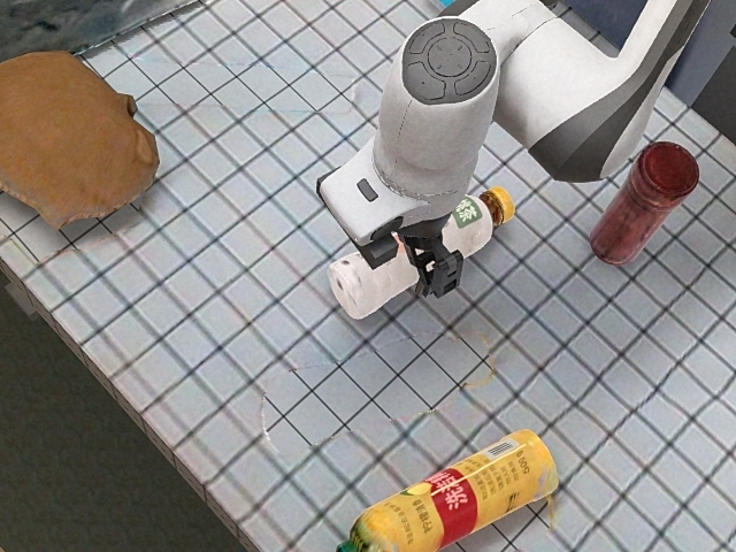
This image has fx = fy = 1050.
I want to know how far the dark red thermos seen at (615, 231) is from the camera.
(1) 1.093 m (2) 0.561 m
(1) 1.093 m
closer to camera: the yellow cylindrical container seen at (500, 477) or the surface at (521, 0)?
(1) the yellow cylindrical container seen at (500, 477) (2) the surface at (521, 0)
(2) the surface at (521, 0)
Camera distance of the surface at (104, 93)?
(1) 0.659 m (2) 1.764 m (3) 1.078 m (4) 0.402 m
(3) 1.078 m
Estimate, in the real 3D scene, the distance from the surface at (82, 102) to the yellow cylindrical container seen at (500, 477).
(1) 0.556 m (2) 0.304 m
(1) 0.556 m
